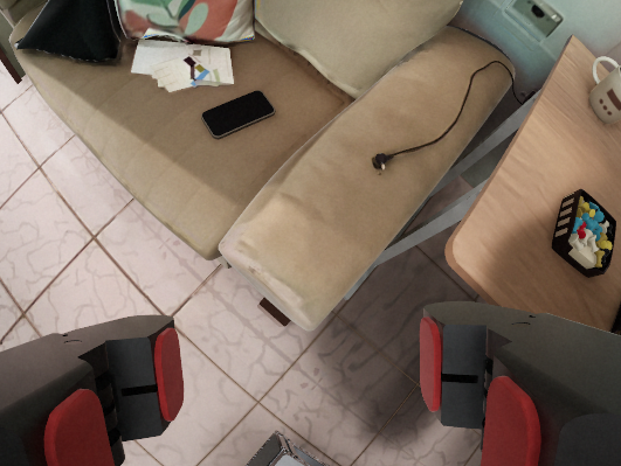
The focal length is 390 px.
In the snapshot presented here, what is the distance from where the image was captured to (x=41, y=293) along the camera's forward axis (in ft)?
3.175

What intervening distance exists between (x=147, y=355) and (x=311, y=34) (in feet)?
2.677

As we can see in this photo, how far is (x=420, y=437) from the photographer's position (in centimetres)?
105.9

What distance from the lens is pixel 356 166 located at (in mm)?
587

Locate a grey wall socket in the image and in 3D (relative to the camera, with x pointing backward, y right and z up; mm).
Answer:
(537,19), at (-689, 530, 490)

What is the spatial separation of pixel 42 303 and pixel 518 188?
48.33 inches

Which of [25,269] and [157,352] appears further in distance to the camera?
[25,269]

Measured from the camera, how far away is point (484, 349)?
0.112m

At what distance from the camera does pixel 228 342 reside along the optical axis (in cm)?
104.3

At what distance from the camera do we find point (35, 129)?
1.086m

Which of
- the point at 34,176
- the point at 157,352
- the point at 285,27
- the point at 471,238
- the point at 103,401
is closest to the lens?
the point at 103,401

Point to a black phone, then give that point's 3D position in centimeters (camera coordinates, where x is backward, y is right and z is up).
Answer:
[248,111], at (-76.6, -12.9, 25.2)

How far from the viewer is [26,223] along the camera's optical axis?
1.007 meters

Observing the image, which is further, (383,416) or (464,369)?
(383,416)

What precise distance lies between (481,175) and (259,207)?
0.963 meters

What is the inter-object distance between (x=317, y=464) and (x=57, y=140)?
1.250m

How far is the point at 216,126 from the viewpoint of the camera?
73.8cm

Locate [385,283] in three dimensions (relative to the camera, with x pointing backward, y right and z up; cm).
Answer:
(-116.8, 23.1, -15.6)

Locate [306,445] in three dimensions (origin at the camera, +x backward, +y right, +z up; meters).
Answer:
(-1.002, -0.010, -0.618)

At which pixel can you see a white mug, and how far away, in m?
[606, 95], 0.479 m
